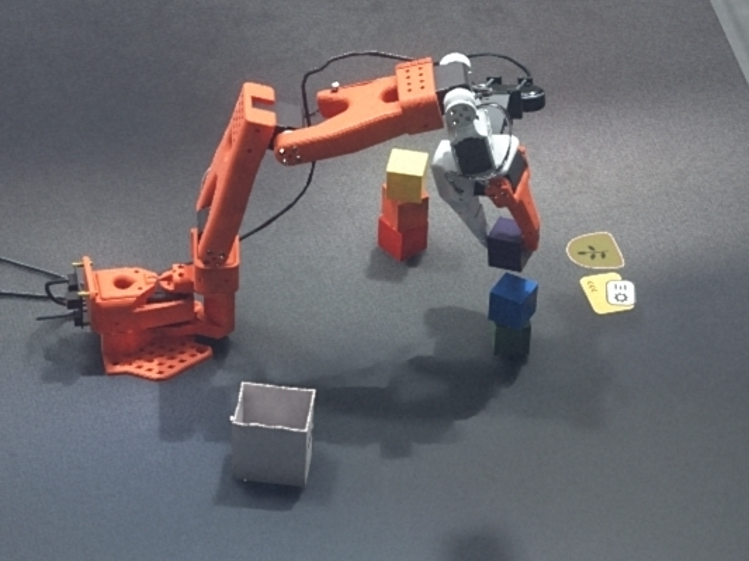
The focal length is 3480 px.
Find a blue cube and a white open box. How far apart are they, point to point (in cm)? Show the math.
Blue cube: pixel (519, 301), depth ≈ 277.0 cm
White open box: pixel (269, 415), depth ≈ 270.0 cm
Offset in the image plane ≈ 21.4 cm
Depth offset = 277.0 - 270.0 = 7.0 cm
Total distance = √(offset in the image plane² + depth offset²) = √(21.4² + 7.0²) = 22.5 cm
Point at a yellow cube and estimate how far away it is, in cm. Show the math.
Position in the image: (399, 179)
Opposite edges: (403, 201), (410, 151)
Apparent span = √((410 - 403)² + (201 - 151)²) = 50 px
Physical span ≈ 4.1 cm
Depth = focal length · physical span / apparent span = 3480 · 4.1 / 50 = 285.4 cm
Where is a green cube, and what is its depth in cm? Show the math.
Position in the image: (507, 342)
Opposite edges: (490, 338), (530, 338)
Apparent span = 530 - 490 = 40 px
Physical span ≈ 3.2 cm
Depth = focal length · physical span / apparent span = 3480 · 3.2 / 40 = 278.4 cm
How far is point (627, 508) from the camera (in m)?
2.680
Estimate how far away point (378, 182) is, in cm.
297.6
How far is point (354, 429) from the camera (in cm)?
273.4
